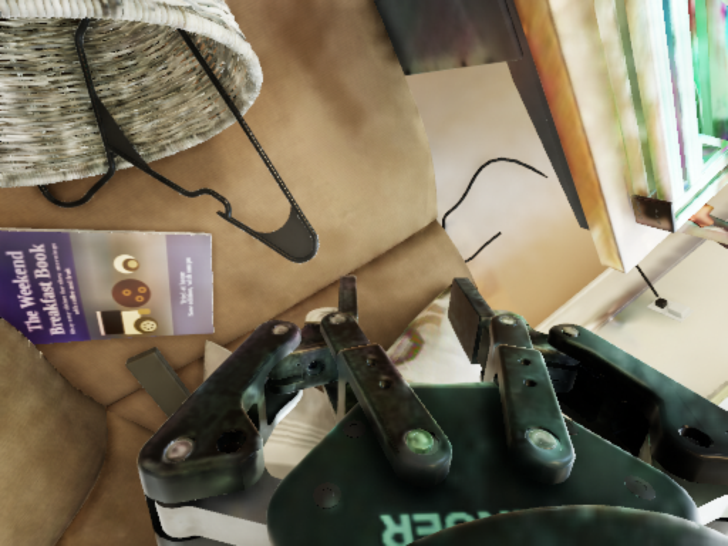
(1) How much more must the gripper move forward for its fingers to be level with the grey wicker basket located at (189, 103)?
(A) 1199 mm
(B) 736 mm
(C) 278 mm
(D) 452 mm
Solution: C
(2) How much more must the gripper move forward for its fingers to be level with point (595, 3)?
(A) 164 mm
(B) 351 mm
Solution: A
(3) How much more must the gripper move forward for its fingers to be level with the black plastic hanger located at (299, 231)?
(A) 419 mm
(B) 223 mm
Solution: B
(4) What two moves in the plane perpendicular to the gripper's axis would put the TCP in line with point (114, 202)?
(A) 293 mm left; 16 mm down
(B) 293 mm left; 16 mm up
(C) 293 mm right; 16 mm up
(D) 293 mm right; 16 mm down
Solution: A
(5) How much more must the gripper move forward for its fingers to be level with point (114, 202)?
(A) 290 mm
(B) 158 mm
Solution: A
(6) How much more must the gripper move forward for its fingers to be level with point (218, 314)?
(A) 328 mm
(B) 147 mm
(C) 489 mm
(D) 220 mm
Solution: A
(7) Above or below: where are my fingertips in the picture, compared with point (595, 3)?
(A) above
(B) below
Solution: B
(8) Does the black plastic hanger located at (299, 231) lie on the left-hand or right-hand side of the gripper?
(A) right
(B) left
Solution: B
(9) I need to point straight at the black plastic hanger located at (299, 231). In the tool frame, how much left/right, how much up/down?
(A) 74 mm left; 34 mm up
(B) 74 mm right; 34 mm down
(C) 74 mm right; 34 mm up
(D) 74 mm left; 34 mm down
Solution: D
